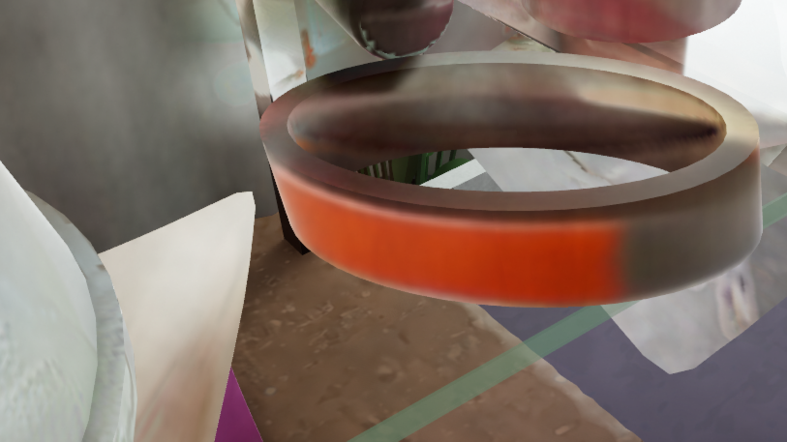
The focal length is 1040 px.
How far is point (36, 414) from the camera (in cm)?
10.6
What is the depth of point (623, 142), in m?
0.16
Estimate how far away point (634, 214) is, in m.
0.13
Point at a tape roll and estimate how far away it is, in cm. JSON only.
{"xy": [435, 93], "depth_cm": 16.3}
